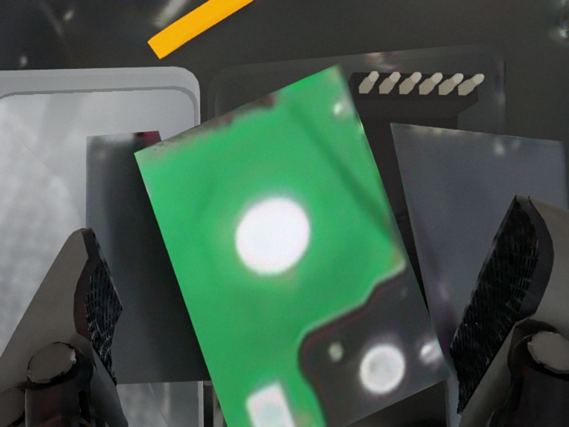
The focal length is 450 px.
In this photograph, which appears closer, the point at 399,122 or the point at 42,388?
the point at 42,388

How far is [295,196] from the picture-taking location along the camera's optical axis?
135mm

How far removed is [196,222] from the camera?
0.131 m

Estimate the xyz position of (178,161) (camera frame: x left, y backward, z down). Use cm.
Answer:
(3.1, -13.2, -1.6)

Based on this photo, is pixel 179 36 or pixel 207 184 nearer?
pixel 207 184

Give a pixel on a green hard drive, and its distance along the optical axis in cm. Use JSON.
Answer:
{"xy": [252, 230], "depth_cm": 13.3}

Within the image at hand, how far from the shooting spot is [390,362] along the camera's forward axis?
0.134m

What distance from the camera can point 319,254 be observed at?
135 millimetres

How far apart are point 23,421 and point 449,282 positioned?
123mm

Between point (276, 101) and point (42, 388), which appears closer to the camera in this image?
point (42, 388)

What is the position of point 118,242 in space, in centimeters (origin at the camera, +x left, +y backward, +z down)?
(5.1, -13.8, 0.9)

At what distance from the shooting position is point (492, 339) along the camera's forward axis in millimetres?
100

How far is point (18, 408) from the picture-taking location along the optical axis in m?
0.079

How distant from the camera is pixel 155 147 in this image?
0.433 feet

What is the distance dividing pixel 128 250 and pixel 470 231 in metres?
0.112

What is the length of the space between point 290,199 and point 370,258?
0.030 metres

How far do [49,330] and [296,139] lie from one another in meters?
0.083

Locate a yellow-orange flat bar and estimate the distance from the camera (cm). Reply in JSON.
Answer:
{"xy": [181, 27], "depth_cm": 19.1}

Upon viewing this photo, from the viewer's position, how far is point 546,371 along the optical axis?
7.1 centimetres
